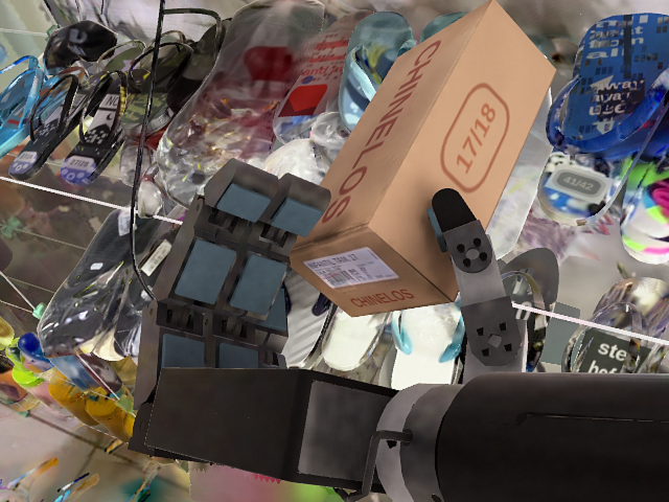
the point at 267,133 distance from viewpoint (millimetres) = 680
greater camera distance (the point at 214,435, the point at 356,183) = point at 356,183
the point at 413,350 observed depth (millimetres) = 884
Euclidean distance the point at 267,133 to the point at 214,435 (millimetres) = 468
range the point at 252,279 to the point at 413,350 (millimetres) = 554
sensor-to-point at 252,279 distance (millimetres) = 361
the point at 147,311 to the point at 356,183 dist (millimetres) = 133
